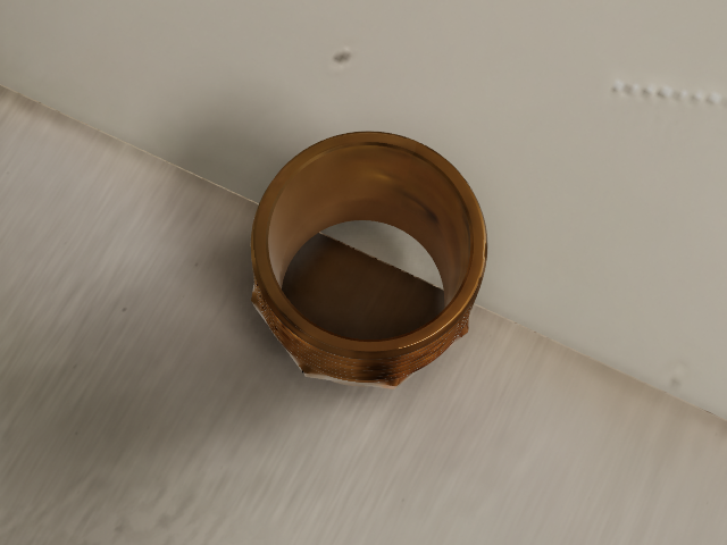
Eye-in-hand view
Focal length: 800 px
Operator: distance the spot at pixel (x=65, y=189) and the brass threaded pipe fitting at (x=373, y=192)
Robot: Somewhere around 0.059 m.
Operator: Check whether the distance from the camera to the spot at pixel (x=65, y=189) exceeds 0.077 m.
Robot: Yes.
Operator: Distance of the brass threaded pipe fitting at (x=373, y=192) from the lens?
Robot: Around 0.126 m.
